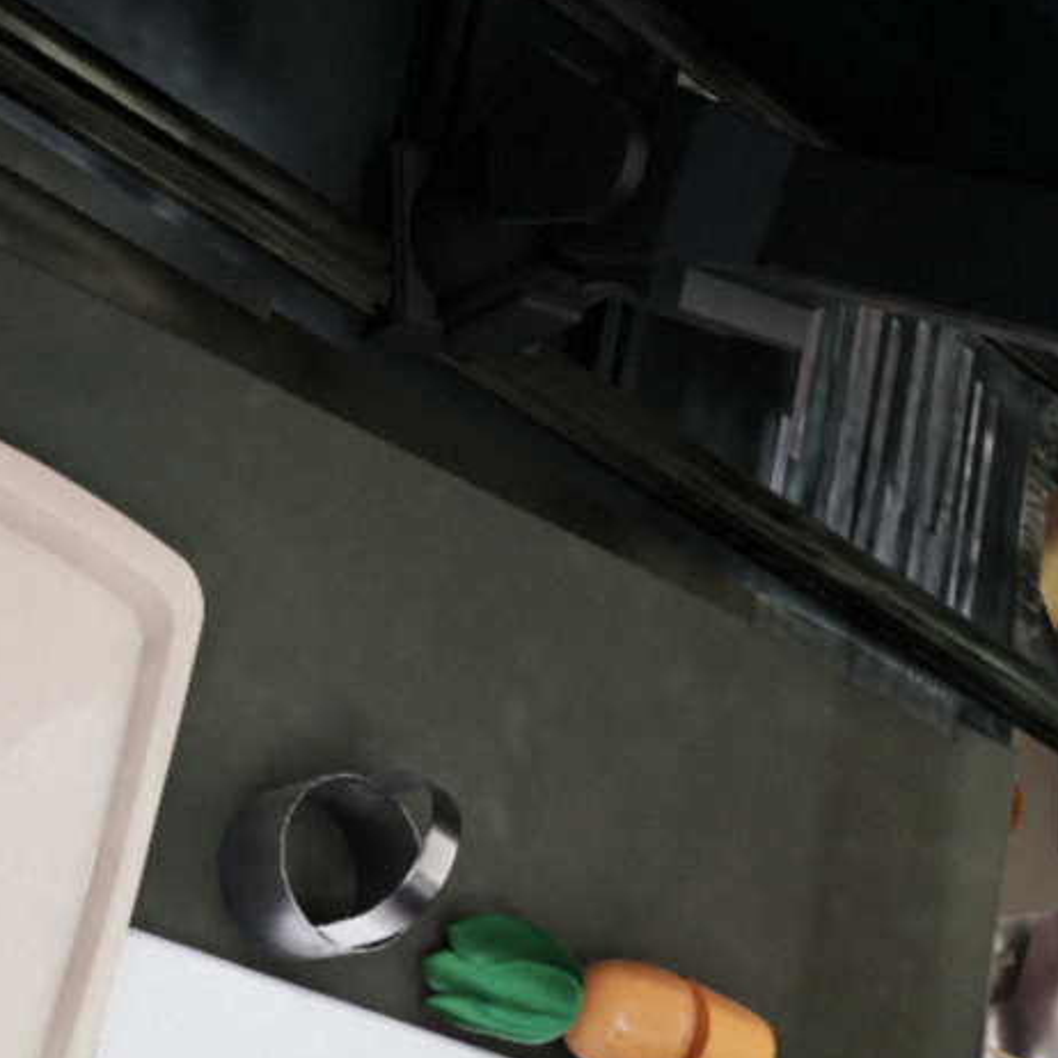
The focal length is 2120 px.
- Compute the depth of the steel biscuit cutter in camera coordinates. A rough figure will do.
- 0.68 m
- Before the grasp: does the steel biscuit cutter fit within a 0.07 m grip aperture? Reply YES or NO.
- YES
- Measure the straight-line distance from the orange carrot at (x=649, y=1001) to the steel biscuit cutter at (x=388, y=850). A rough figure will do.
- 0.11 m
